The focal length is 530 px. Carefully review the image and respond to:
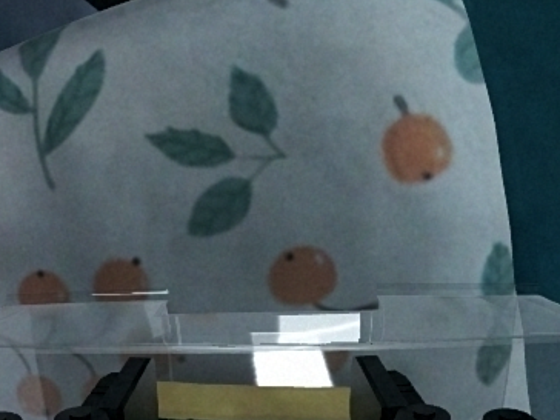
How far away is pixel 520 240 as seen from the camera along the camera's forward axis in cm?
19.1

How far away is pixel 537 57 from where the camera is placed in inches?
7.21

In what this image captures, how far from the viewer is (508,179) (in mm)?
188

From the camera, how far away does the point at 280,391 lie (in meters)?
0.180

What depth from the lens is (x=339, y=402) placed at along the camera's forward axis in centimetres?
17.2

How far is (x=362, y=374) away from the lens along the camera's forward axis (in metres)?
0.135
